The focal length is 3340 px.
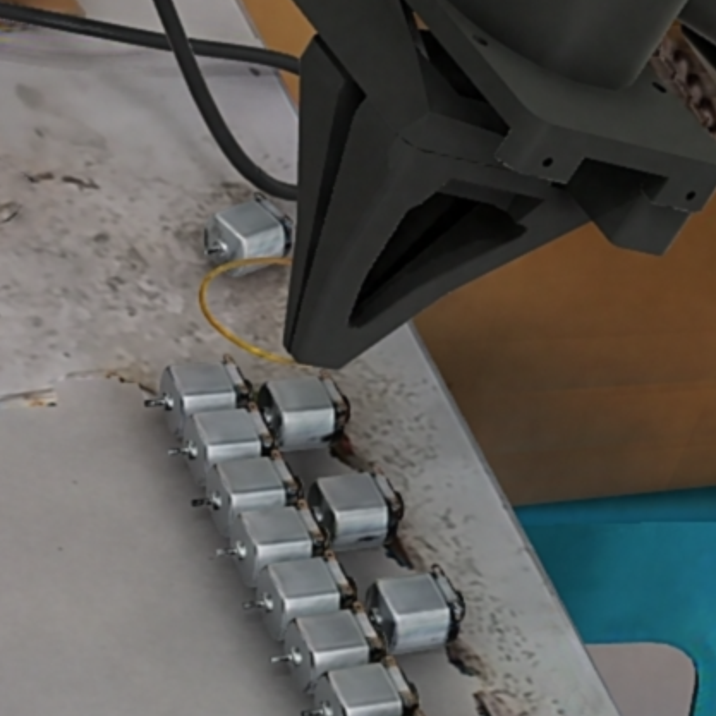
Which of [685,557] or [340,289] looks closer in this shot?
[340,289]

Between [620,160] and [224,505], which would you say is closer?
[620,160]

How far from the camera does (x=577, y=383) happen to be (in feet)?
4.551

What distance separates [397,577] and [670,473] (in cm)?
60.1

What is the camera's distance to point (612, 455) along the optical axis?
1.416 m

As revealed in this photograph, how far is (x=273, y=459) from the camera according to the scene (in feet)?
2.868

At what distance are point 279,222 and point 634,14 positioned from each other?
0.246 meters

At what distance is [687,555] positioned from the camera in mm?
1450

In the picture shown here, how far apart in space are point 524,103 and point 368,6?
0.198 ft

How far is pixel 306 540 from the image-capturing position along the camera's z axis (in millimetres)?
852

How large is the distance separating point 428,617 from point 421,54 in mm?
166

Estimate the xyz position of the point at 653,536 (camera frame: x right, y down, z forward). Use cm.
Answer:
(12.7, 7.7, 143.8)

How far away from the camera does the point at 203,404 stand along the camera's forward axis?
89.0 cm

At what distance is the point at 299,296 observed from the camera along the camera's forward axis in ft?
2.573

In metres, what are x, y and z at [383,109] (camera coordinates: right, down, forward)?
(0.006, -0.055, 0.739)

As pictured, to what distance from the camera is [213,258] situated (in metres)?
0.964

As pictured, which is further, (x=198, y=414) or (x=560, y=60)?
(x=198, y=414)

